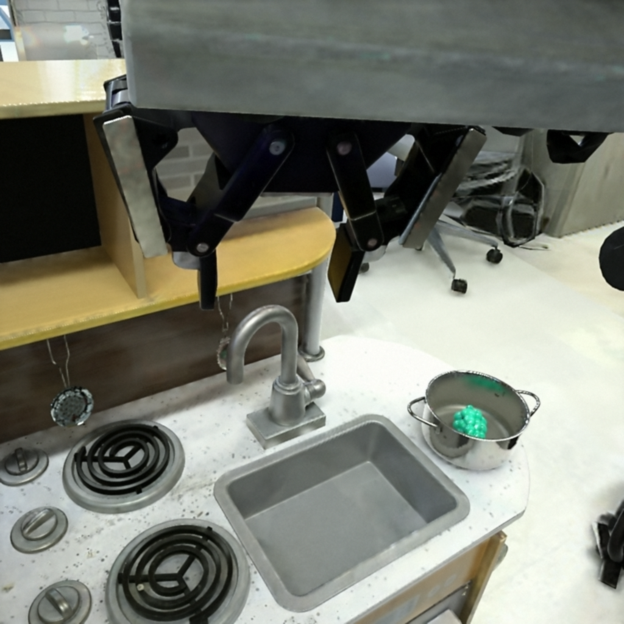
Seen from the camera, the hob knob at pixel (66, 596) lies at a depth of 51 centimeters.
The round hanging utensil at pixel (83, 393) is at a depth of 63 centimeters.
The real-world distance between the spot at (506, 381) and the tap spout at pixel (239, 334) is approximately 137 centimeters.
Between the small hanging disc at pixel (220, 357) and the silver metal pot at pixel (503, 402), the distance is 38 centimeters.
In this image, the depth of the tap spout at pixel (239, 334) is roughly 59 centimeters.
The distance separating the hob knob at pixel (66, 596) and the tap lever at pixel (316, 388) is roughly 35 centimeters.
